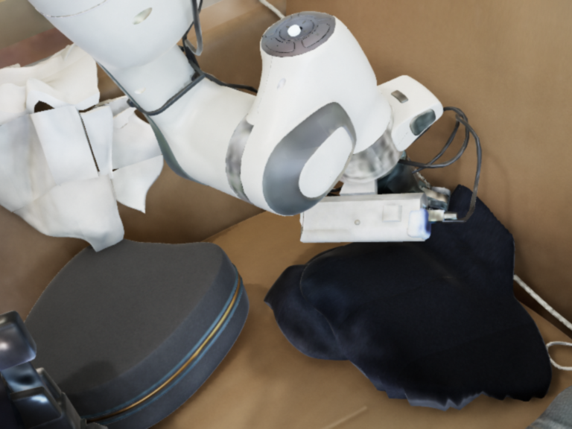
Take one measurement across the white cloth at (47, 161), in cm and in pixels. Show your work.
True size: about 18.1 cm
Edges: (0, 204), (121, 96)
Apparent size = sqrt((121 - 0)^2 + (204 - 96)^2) = 162 px
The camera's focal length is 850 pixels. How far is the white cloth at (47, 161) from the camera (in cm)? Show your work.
Depth = focal length * true size / apparent size = 850 * 18.1 / 162 = 95.0 cm
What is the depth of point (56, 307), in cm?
90.8
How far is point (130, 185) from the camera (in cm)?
102.3
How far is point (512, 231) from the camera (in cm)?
90.4
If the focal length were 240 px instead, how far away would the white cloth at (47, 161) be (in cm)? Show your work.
Depth = focal length * true size / apparent size = 240 * 18.1 / 162 = 26.8 cm
